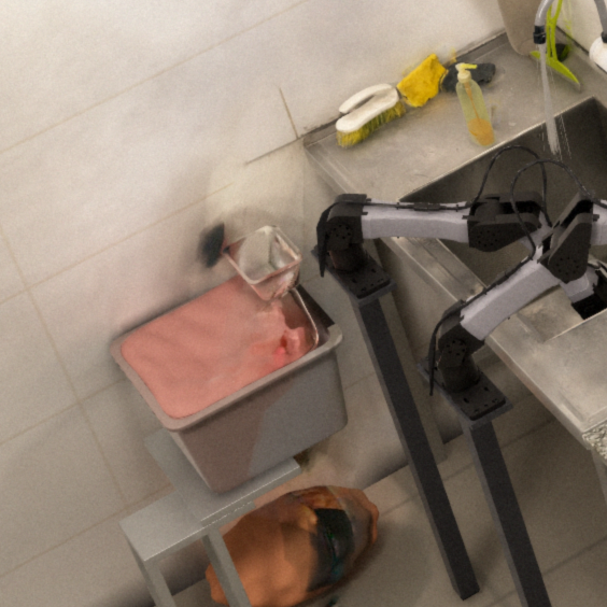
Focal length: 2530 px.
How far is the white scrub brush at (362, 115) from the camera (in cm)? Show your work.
True size ≈ 14.3 cm
Opposite edges: (336, 132), (397, 93)
Apparent size = √((397 − 336)² + (132 − 93)²) = 72 px
Distance = focal length × true size / apparent size = 2530 × 14.3 / 72 = 502.5 cm
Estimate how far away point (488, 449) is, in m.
4.391
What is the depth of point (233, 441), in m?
4.844
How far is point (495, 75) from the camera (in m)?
5.053
